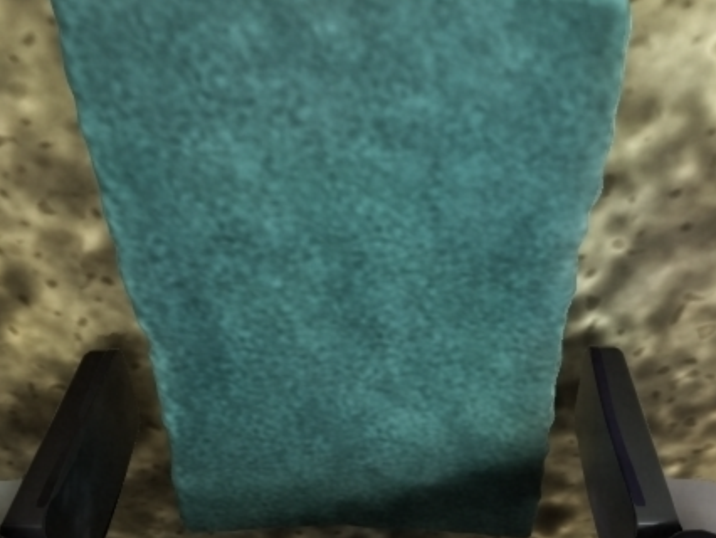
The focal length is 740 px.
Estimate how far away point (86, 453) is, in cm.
12.1
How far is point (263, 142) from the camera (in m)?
0.099
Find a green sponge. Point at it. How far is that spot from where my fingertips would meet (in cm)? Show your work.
Where the fingertips would meet: pixel (361, 338), depth ≈ 15.3 cm
Green sponge: pixel (372, 375), depth ≈ 12.5 cm
Ahead = object depth − fingertip depth = 12.5 − 15.3 = -2.8 cm
Right of the fingertips ≈ 0.3 cm
Down from the fingertips ≈ 0.2 cm
Total distance = √(ahead² + right² + down²) = √((-2.8)² + 0.3² + 0.2²) = 2.8 cm
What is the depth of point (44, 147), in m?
0.121
